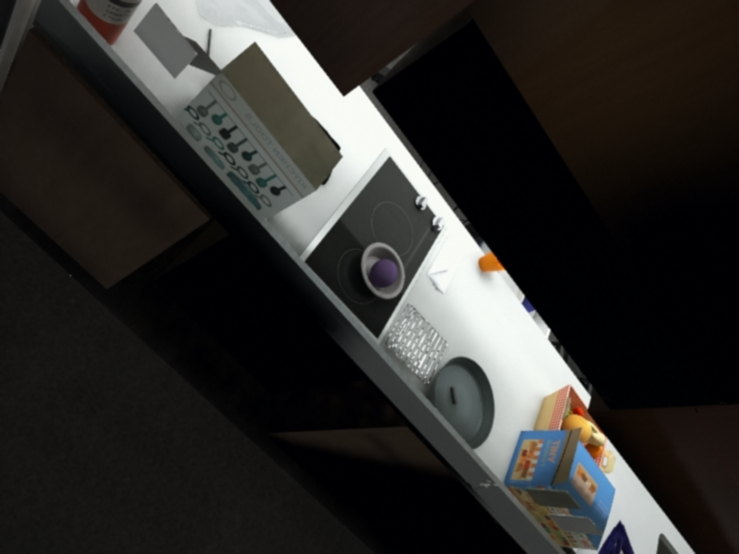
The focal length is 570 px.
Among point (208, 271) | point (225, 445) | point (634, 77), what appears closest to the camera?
point (634, 77)

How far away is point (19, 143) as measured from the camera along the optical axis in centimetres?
141.2

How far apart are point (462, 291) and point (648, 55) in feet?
3.719

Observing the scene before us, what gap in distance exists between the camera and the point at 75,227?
1.591 m

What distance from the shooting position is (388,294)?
1456mm

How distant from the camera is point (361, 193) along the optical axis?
5.017 ft

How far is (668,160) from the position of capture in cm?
70.2

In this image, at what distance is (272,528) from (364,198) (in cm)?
131.5

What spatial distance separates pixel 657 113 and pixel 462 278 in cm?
109.2

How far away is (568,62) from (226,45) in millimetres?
936

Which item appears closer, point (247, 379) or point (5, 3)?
point (5, 3)

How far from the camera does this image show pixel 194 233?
2147 mm

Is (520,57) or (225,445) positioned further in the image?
(225,445)

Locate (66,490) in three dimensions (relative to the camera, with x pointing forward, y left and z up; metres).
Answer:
(1.690, 0.904, -0.637)

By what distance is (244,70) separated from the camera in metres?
1.073

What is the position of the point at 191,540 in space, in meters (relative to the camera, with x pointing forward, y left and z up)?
(1.890, 0.597, -0.880)

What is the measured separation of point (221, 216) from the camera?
4.038ft
